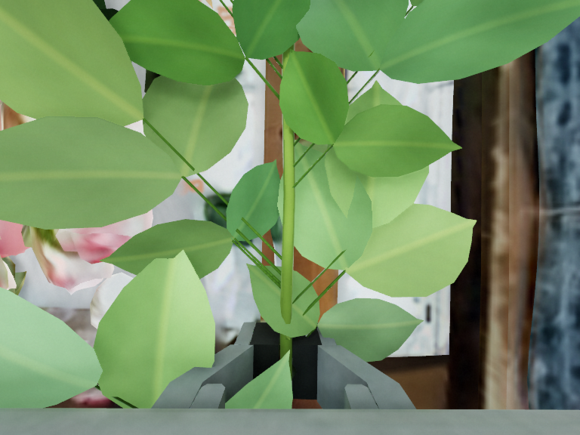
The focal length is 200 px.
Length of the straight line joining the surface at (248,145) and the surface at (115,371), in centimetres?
19.0
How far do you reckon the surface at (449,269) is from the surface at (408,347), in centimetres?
19.6
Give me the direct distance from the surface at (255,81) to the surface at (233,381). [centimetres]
23.6
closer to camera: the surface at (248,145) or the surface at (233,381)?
surface at (233,381)
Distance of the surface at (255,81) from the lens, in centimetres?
20.4
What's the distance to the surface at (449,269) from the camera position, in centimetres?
6.4
